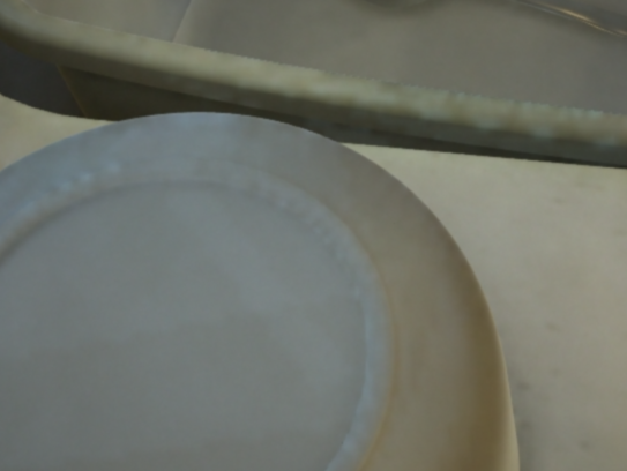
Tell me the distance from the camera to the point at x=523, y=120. 41.7 centimetres
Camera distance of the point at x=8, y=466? 25.2 centimetres
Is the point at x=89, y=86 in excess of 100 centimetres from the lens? No
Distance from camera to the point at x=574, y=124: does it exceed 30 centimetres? Yes
